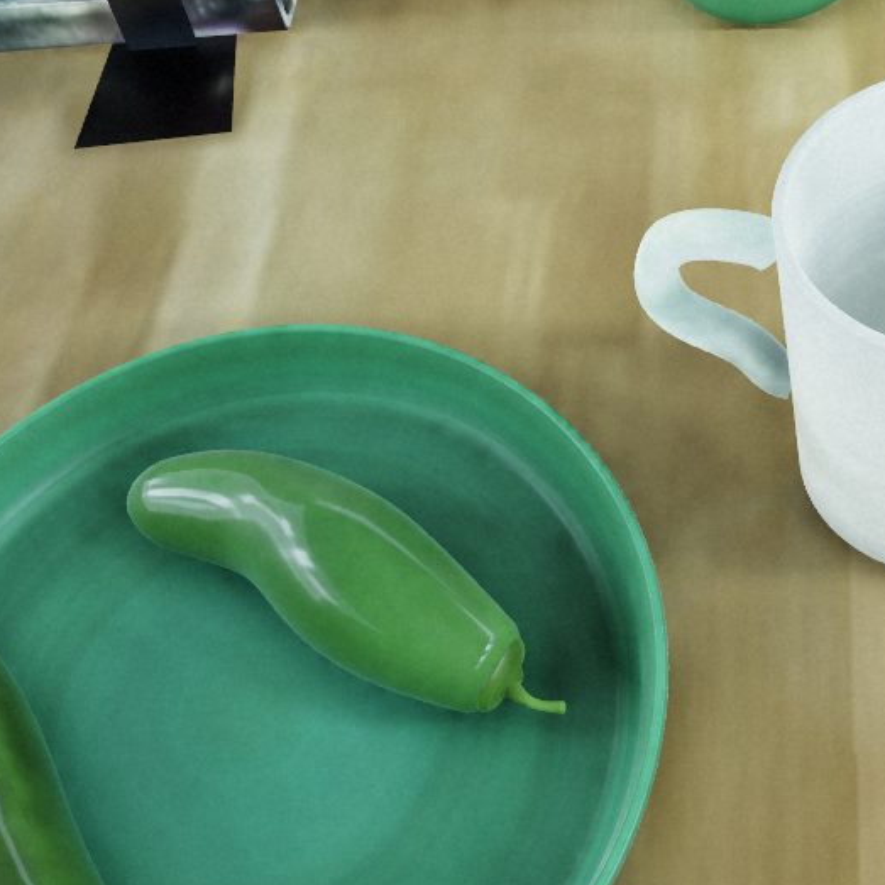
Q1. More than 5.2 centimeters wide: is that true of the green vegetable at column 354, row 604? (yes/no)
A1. no

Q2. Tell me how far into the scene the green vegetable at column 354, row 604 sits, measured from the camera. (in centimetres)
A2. 28.9

